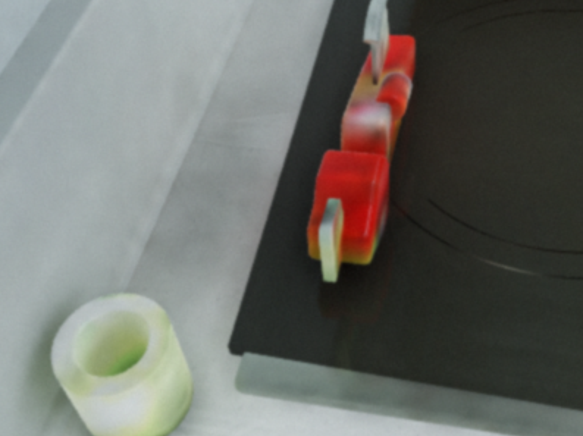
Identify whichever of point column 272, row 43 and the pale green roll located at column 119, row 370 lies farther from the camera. point column 272, row 43
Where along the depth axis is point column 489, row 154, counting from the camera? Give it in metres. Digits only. 0.380
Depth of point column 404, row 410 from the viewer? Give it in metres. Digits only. 0.306
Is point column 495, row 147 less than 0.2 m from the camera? No
